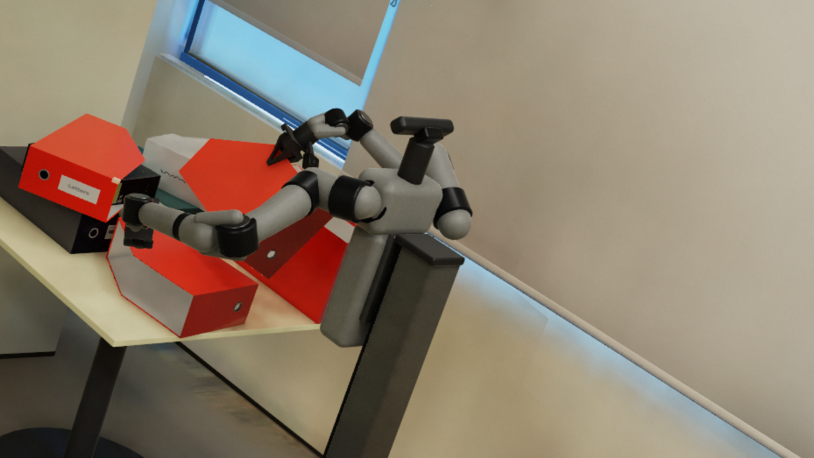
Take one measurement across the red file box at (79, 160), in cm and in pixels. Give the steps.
Actual size ≈ 24.6 cm
Endpoints: (34, 143), (123, 178)
Size in the image = √((123 - 34)² + (178 - 143)²) = 96 px
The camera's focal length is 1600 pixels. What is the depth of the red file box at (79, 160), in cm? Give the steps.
Depth = focal length × actual size / size in the image = 1600 × 24.6 / 96 = 410.0 cm
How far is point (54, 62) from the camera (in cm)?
473.6
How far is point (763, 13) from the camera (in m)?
4.099
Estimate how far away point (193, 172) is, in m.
4.127
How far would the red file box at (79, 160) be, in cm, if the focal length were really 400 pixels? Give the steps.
Depth = focal length × actual size / size in the image = 400 × 24.6 / 96 = 102.5 cm
